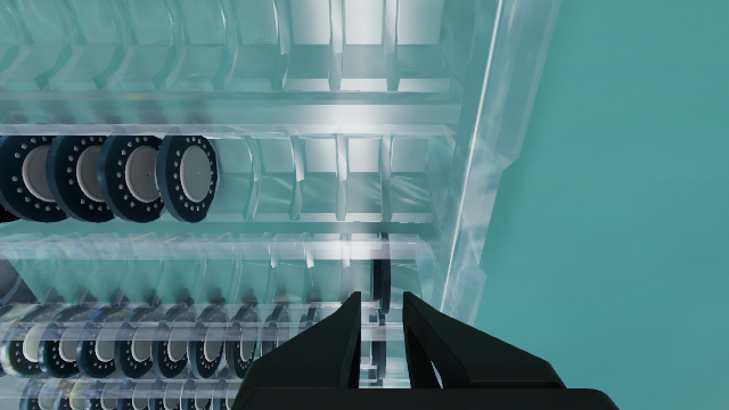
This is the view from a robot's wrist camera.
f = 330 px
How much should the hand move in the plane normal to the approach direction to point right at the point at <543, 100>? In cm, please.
right: 6.9 centimeters, up: 8.4 centimeters
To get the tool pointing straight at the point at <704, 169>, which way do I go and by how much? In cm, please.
right: 15.6 centimeters, up: 5.2 centimeters
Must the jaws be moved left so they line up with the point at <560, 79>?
no
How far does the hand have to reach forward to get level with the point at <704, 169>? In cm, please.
3.4 centimeters
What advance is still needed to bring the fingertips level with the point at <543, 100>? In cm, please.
2.6 centimeters
